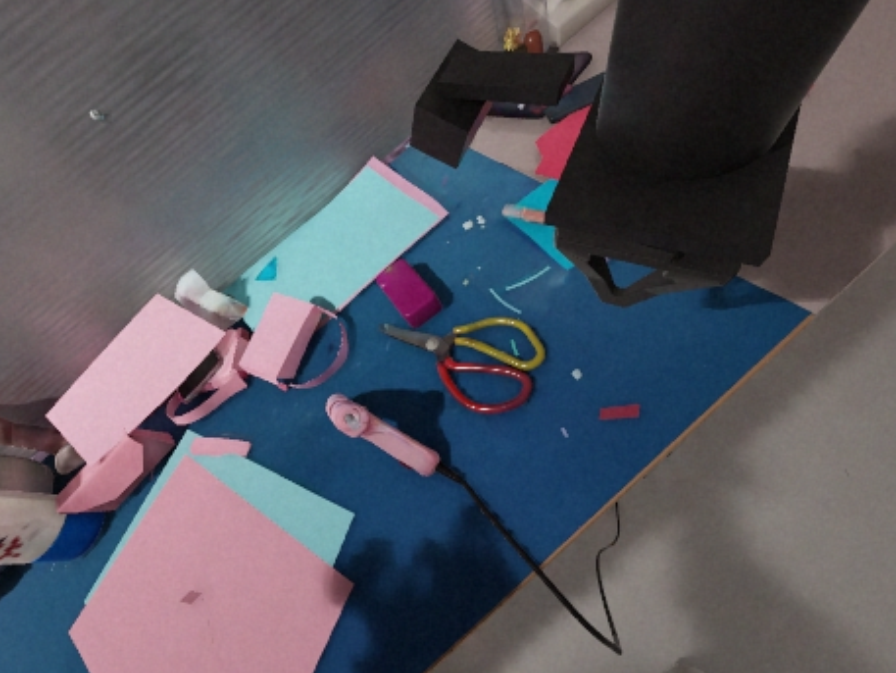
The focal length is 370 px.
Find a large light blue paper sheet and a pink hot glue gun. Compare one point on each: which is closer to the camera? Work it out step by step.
Large light blue paper sheet: pixel (320, 271), depth ~ 55.5 cm
Pink hot glue gun: pixel (349, 411), depth ~ 30.7 cm
Compare the depths: 30.7 < 55.5
Closer to the camera: pink hot glue gun
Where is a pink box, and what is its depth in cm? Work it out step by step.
Pixel: (271, 358)
Opposite edges: (267, 380), (306, 302)
Span in the image = sqrt((306 - 267)**2 + (380 - 302)**2) = 87 px
Real span ~ 10.8 cm
Depth = focal length * real span / span in the image = 370 * 10.8 / 87 = 45.9 cm
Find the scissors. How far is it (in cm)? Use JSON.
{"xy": [442, 356], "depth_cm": 40.2}
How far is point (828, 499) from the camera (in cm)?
77.9
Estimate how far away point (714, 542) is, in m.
0.813
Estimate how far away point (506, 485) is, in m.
0.325
